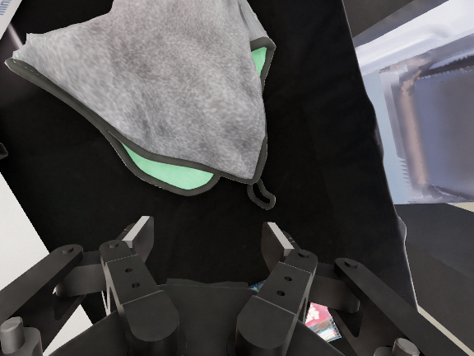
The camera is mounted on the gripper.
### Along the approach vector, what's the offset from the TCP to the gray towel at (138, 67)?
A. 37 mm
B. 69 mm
B.

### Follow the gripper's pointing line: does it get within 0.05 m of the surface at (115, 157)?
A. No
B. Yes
A.

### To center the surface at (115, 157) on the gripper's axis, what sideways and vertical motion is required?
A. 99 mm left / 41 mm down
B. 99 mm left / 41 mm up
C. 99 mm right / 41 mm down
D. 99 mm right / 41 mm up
B.

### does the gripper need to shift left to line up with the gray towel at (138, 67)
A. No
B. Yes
B.

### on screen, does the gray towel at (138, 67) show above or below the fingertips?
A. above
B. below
A.

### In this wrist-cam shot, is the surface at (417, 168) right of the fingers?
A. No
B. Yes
B.

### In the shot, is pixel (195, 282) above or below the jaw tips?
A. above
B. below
B.

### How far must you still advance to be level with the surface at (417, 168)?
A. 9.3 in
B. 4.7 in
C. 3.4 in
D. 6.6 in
A.

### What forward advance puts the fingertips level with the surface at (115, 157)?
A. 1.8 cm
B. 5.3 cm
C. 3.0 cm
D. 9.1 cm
D.

